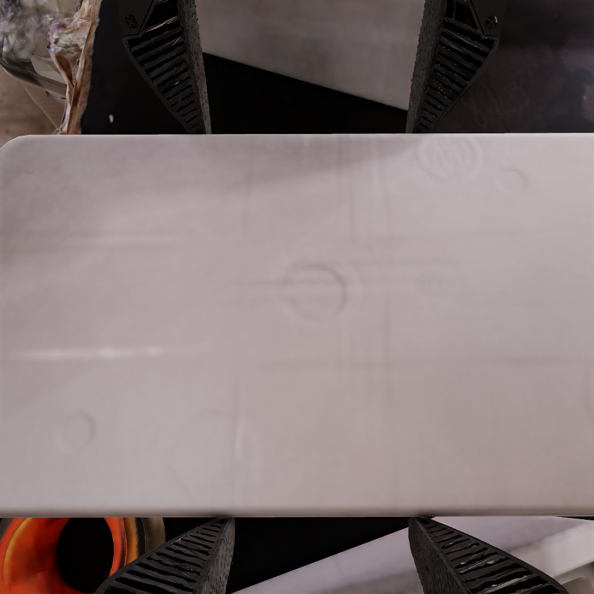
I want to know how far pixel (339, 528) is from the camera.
36.1 centimeters
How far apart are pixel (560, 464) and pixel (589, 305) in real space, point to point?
6.2 centimeters
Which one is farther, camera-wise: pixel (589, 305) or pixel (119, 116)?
Pixel (119, 116)
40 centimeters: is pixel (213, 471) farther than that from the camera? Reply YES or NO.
NO
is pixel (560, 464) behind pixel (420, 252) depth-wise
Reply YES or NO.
NO
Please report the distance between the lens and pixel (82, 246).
19.2 centimeters
